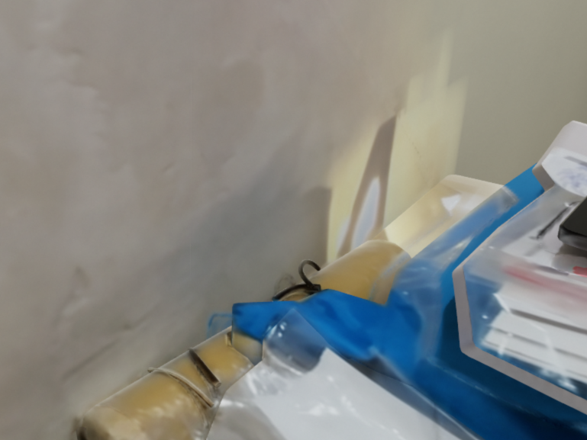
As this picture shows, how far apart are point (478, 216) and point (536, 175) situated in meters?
0.08

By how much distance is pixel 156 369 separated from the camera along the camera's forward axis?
2.270 ft

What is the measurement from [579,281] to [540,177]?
197mm

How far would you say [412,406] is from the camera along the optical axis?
2.265 ft

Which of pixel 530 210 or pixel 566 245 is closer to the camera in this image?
pixel 566 245

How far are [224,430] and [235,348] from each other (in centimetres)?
9.2

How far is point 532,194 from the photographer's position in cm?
90.6

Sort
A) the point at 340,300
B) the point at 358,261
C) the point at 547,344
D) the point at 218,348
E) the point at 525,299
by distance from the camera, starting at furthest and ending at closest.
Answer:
the point at 358,261 → the point at 340,300 → the point at 218,348 → the point at 525,299 → the point at 547,344

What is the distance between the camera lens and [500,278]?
25.06 inches

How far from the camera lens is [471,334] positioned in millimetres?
593

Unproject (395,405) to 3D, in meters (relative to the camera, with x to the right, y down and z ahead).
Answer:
(0.080, 0.146, 0.688)

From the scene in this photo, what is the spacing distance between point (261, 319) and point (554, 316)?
0.790 ft

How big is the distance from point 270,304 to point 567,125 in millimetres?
377

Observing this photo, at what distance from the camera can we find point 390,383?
0.71m

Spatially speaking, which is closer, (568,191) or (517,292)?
(517,292)

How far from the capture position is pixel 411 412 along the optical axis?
68.4 centimetres

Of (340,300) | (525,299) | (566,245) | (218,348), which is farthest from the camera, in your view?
(340,300)

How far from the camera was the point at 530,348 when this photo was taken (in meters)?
0.57

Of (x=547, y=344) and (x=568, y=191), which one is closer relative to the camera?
(x=547, y=344)

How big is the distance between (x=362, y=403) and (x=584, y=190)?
0.26 metres

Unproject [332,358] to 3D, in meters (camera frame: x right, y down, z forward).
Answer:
(0.032, 0.114, 0.715)

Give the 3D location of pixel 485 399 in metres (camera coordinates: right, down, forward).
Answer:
(0.147, 0.138, 0.677)

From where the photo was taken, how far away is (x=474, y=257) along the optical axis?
667 mm
